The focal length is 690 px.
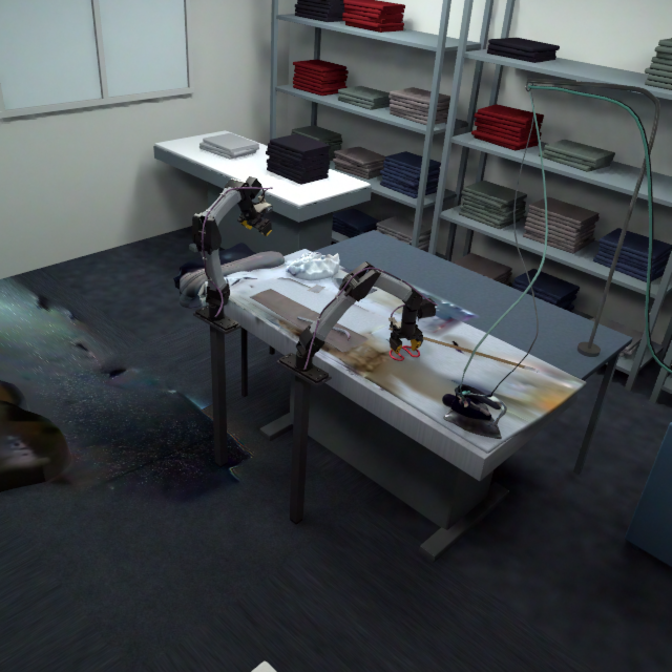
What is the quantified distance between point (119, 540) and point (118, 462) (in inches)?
18.94

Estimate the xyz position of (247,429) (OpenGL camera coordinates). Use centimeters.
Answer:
(-44.8, -47.5, -349.6)

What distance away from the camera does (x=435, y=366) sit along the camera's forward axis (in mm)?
2680

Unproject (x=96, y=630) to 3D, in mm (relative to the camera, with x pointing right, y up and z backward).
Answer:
(-861, -1057, -2483)

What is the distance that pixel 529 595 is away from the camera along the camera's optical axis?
8.981 feet

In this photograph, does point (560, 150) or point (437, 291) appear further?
point (560, 150)

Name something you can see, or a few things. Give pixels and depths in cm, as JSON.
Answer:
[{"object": "green steam hose", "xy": [464, 401], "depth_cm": 230.2}, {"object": "taupe fabric panel", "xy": [272, 299], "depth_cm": 306.0}, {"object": "crumpled white cloth", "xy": [316, 263], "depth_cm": 327.0}]

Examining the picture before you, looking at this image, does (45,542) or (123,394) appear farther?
(123,394)

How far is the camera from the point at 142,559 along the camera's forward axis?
2766 mm

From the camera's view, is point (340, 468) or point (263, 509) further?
point (340, 468)

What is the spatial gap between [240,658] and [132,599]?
488mm

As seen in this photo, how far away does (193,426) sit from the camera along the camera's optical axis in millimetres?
3490

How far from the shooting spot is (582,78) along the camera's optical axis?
362.8 cm

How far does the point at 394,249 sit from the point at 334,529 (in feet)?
4.86

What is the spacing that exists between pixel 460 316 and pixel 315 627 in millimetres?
1409

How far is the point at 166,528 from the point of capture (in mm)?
2909

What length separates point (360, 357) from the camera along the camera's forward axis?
8.872 feet

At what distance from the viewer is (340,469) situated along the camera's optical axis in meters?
3.29
